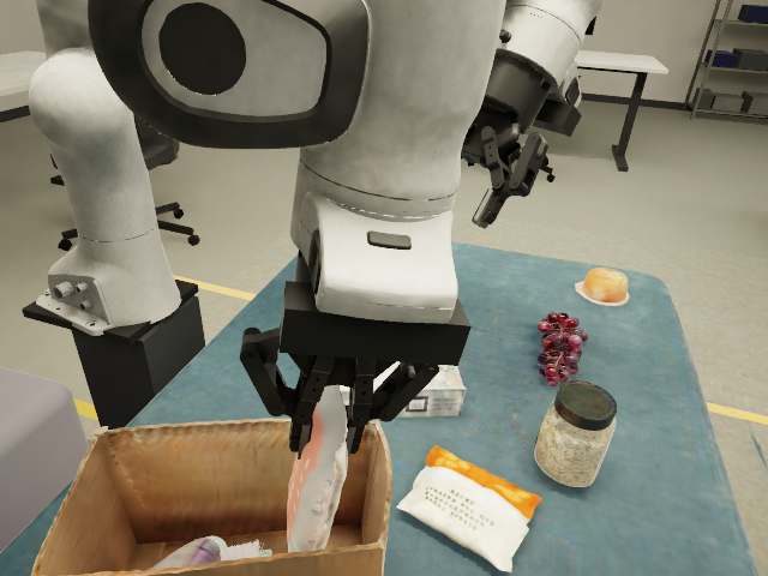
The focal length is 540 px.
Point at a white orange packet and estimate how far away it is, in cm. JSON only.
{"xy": [453, 502], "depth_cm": 56.2}
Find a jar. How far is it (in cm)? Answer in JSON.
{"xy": [556, 442], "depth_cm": 59.0}
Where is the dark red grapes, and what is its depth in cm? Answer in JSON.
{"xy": [557, 351], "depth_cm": 80.7}
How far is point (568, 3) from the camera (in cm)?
52.3
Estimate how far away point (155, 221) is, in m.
0.820
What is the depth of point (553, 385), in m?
0.763
